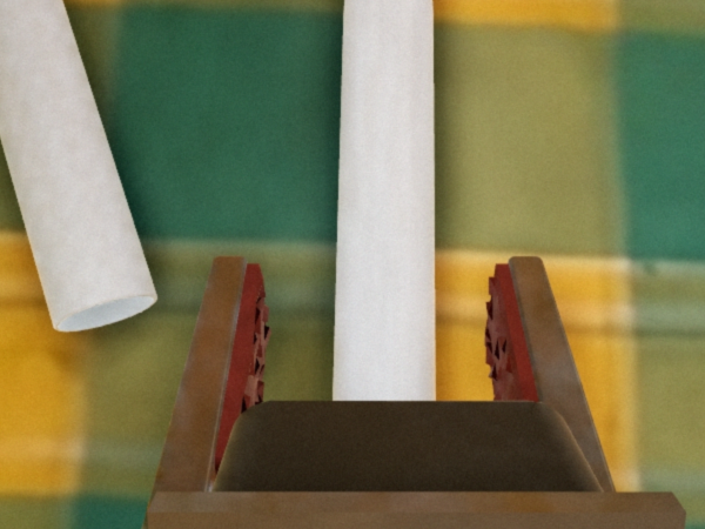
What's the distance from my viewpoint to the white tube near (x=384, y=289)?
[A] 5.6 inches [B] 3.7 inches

[A]

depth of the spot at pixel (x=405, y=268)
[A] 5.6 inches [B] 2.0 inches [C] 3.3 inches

[A]

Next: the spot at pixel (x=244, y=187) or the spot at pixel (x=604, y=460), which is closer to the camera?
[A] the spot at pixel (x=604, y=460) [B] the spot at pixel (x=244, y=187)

[A]

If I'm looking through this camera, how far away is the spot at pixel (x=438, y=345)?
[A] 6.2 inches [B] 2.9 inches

[A]

